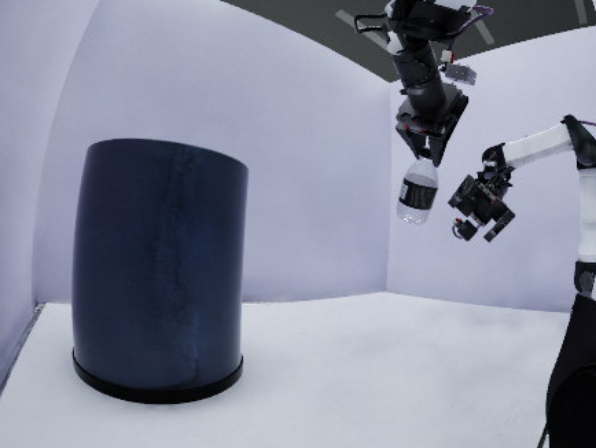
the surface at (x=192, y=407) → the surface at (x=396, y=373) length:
268 mm
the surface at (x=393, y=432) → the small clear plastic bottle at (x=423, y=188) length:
351 mm
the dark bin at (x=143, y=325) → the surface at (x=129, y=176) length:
140 mm
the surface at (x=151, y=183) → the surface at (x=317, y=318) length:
533 mm
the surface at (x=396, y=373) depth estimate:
371 mm
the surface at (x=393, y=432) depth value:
229 mm
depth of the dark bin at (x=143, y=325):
249 mm
